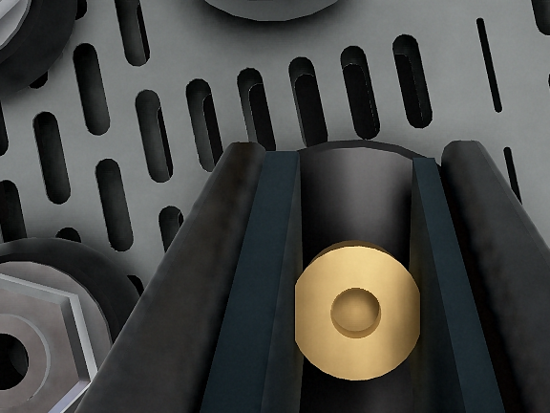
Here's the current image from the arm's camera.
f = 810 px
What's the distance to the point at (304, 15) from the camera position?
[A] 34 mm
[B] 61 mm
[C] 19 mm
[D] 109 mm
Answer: D
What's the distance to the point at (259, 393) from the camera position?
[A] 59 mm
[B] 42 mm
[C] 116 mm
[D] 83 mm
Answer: B
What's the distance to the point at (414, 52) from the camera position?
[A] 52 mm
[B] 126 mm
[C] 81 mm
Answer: B
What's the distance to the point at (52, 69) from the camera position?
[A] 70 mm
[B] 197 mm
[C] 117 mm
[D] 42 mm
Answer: C
